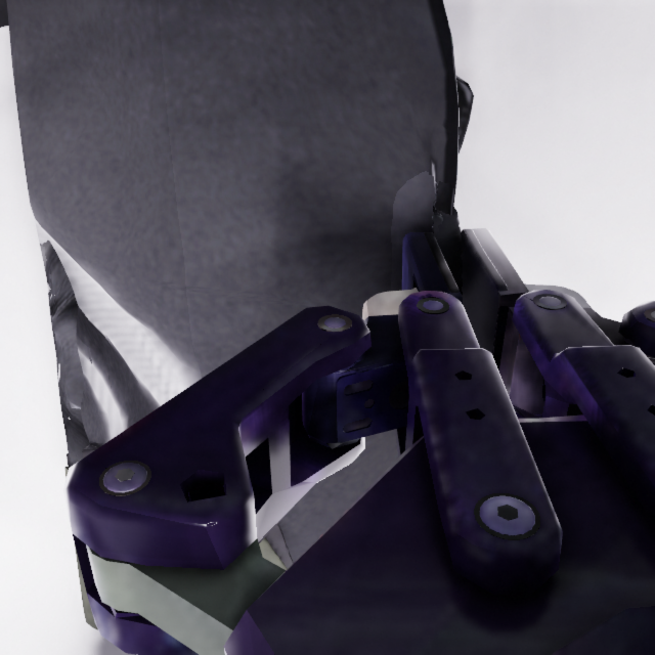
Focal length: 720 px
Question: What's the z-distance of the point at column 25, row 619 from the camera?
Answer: I'd say 264 millimetres.

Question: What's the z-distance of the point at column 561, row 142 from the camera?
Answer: I'd say 245 millimetres.

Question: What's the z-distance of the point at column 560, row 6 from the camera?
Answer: I'd say 237 millimetres.

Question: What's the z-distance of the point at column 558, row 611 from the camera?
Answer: I'd say 73 millimetres.

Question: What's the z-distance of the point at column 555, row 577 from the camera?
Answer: I'd say 77 millimetres.

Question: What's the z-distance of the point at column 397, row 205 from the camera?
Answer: I'd say 175 millimetres.

